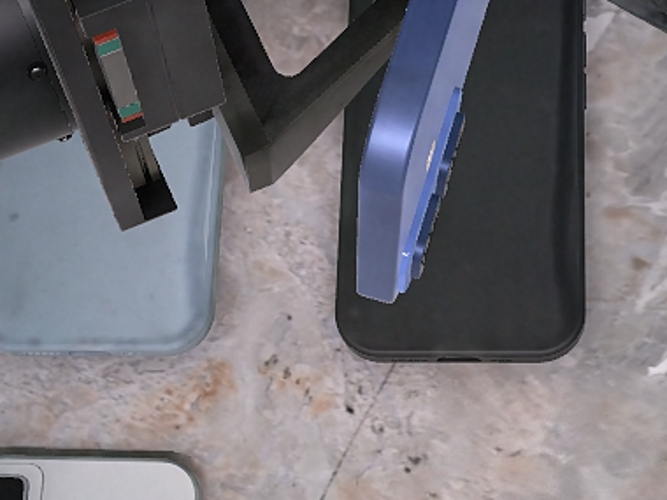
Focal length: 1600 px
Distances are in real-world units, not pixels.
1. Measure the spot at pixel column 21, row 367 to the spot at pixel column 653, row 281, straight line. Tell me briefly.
195 mm or so.
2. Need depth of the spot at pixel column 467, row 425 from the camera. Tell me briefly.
469 mm.
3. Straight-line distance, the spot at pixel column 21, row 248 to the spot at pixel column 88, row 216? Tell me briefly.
About 23 mm, straight-line.
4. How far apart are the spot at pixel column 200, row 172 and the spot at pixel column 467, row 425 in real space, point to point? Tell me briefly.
About 114 mm.
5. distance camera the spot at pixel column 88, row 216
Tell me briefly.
Close to 498 mm.
